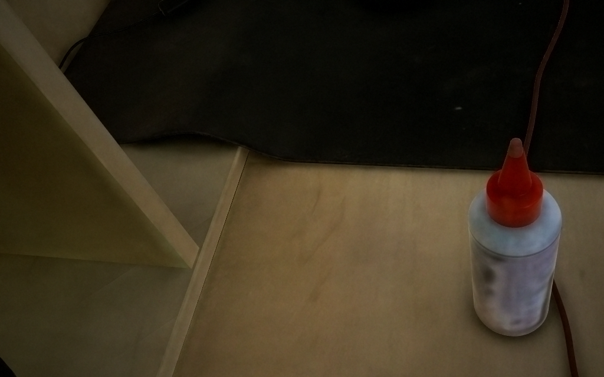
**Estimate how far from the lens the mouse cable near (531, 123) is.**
The depth is 41.6 cm.

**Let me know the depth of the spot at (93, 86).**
The camera is 56.7 cm from the spot at (93, 86).

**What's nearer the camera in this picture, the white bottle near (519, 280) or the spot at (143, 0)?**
The white bottle near (519, 280) is closer to the camera.

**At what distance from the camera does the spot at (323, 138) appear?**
Around 46.7 cm.

